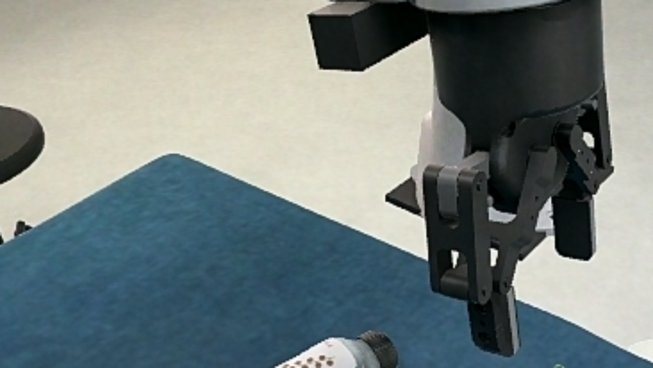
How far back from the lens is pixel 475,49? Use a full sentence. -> The camera is separated from pixel 475,49 by 31.5 cm.
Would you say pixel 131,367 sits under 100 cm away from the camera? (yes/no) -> yes
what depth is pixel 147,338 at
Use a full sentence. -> From where the picture was taken, pixel 147,338 is about 69.4 cm away.
